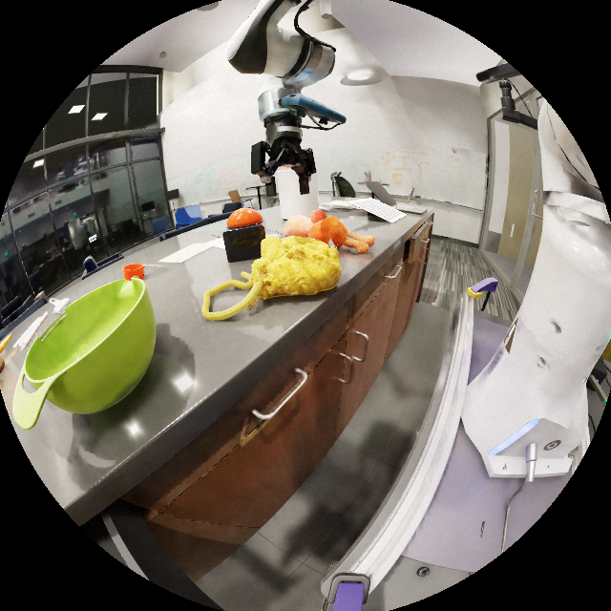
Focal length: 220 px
Of the yellow bag at pixel (307, 267) and the checkered calibration board at pixel (387, 213), the lower depth value goes to the yellow bag.
Measured point to point, point (90, 297) and the paper at pixel (180, 256) are 40.5 cm apart.
Point (90, 297) has a depth from the camera of 20.3 cm.
Between the lime green mixing bowl at pixel (115, 351) and the paper at pixel (180, 256), the one that comes first in depth is the lime green mixing bowl.
In this image, the depth of point (197, 422) is roughly 17.5 cm.
The distance between the camera and point (423, 277) comes out to 177.3 cm.
Relative to the camera, point (540, 293) sits at a depth of 10.5 cm.
